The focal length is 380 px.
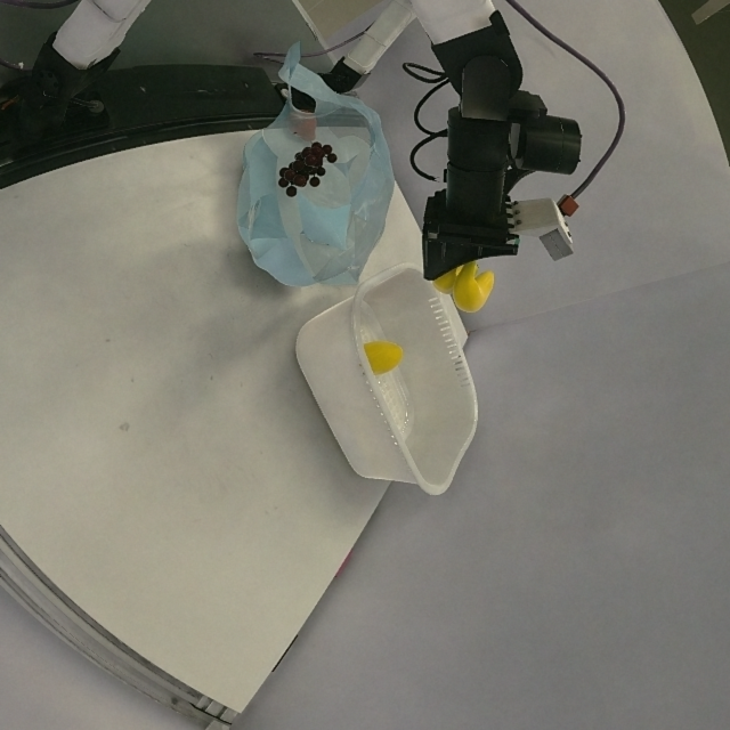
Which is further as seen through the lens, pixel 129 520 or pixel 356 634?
pixel 356 634

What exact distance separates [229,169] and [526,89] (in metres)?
0.777

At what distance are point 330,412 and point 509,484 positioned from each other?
0.309 metres

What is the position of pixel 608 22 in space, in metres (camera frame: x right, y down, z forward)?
(0.610, -0.859, 0.512)

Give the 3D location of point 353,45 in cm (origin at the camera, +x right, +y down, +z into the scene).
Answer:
(-3.6, -94.9, 83.1)

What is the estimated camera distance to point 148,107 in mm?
402

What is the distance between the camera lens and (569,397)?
2.140 feet

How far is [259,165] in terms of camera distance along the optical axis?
0.539 metres

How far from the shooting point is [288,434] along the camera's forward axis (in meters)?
0.530

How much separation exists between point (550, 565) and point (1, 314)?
27.04 inches

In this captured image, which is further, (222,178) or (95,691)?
(222,178)

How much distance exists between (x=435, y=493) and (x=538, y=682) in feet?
1.020

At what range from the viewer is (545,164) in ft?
0.902

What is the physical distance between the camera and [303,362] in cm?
55.0

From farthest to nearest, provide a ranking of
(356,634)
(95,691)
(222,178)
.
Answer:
(222,178), (356,634), (95,691)

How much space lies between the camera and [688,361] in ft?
1.720

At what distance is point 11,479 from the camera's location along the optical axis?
23.5 cm
